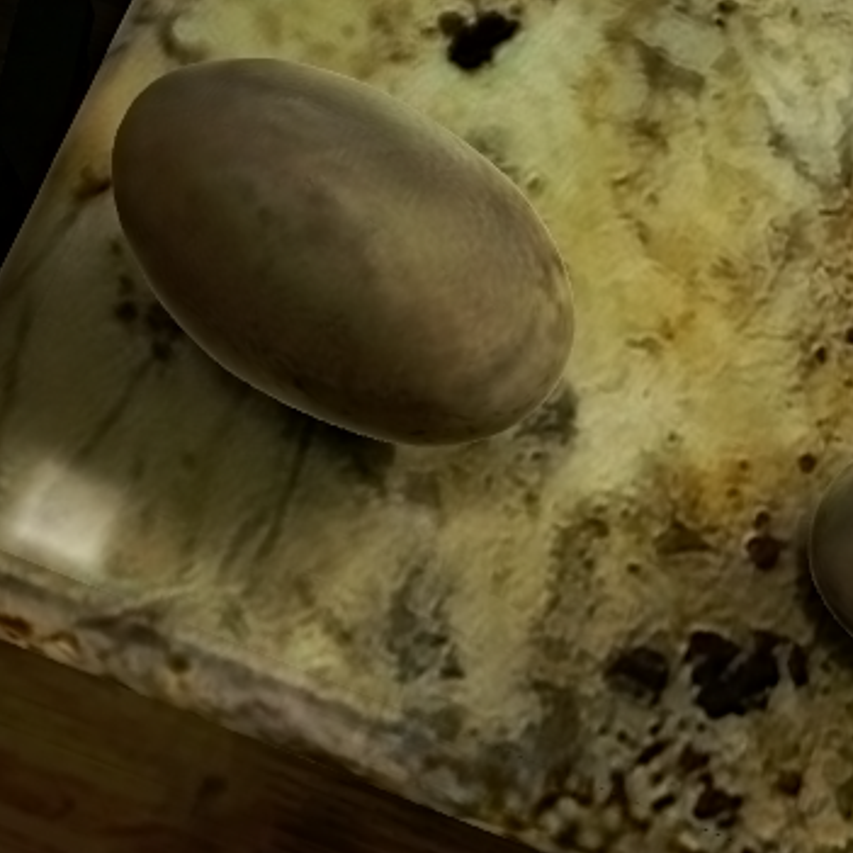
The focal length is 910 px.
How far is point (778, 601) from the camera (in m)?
0.180
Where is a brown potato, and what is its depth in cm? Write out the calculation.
Pixel: (402, 319)
Endpoints: (121, 120), (558, 382)
Size in the image = √((558 − 121)² + (382 − 120)²) = 510 px
Actual size ≈ 8.0 cm
Depth = focal length × actual size ÷ size in the image = 910 × 8.0 ÷ 510 = 14.3 cm
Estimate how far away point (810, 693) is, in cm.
17.8
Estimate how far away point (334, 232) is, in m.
0.130
